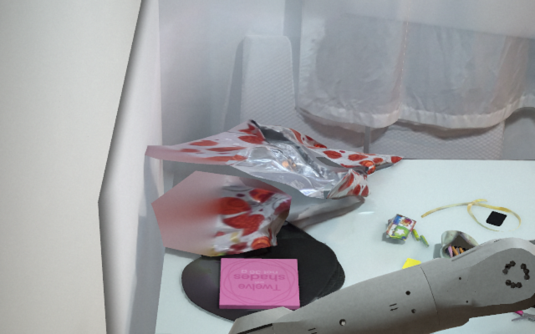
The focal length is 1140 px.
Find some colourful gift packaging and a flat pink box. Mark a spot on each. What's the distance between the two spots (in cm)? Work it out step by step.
Colourful gift packaging: pixel (401, 232), depth: about 295.1 cm
Flat pink box: pixel (242, 279), depth: about 278.2 cm
Gap in the image plane: about 42.1 cm
Depth gap = 295.1 - 278.2 = 16.9 cm
Total distance = sqrt(gap in the image plane^2 + depth gap^2) = sqrt(42.1^2 + 16.9^2) = 45.4 cm
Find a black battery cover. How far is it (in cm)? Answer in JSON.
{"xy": [496, 217], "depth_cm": 306.6}
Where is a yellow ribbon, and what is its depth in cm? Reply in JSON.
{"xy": [512, 213], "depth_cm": 308.4}
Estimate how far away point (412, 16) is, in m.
3.417
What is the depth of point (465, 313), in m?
1.838
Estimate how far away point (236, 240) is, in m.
2.871
